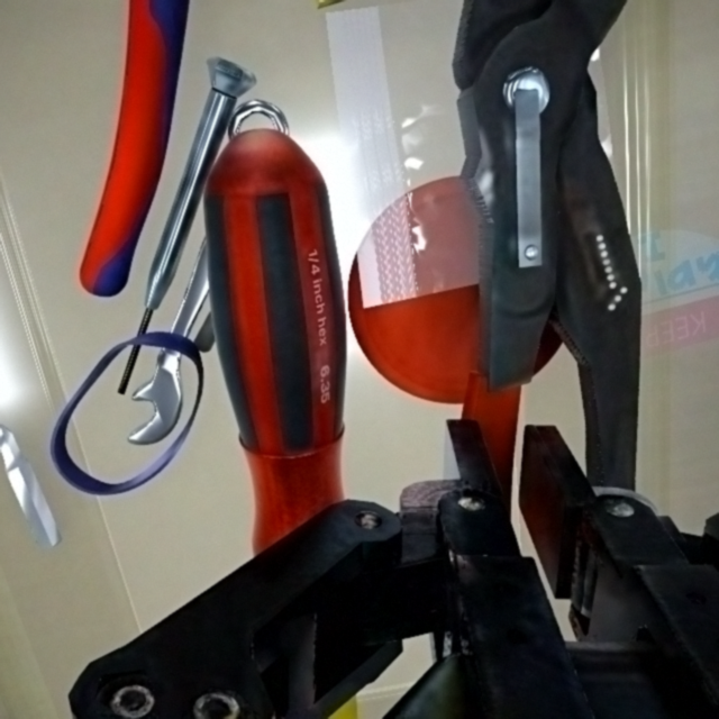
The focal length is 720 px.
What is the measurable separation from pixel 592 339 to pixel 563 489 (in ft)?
0.149

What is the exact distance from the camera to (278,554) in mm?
110

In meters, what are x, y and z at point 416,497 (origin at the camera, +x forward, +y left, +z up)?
(0.138, -0.011, -0.026)

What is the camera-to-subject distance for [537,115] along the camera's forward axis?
15.1cm

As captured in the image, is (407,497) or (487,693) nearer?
(487,693)

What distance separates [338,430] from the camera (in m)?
0.179

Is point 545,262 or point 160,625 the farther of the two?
point 545,262

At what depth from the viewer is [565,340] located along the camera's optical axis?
0.171 m

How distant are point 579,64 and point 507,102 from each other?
0.060ft

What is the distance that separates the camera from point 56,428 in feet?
0.638

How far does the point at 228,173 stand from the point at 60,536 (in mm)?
122

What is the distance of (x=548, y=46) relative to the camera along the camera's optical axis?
5.92 inches

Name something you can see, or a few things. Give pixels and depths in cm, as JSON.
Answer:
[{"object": "large pliers", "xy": [579, 223], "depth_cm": 16.2}, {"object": "small wrench", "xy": [163, 381], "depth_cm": 19.2}, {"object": "small cutting pliers", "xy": [152, 89], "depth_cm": 15.9}, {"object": "blue rubber band", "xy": [57, 460], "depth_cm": 19.8}, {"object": "thin steel screwdriver", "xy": [173, 235], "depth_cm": 17.8}, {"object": "red screwdriver", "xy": [279, 247], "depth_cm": 15.1}]

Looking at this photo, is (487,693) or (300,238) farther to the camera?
(300,238)

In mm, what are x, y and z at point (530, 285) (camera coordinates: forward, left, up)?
(161, -38, 16)

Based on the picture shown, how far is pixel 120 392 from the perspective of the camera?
7.66 inches

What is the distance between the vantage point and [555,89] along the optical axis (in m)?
0.152

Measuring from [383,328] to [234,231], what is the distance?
51 millimetres
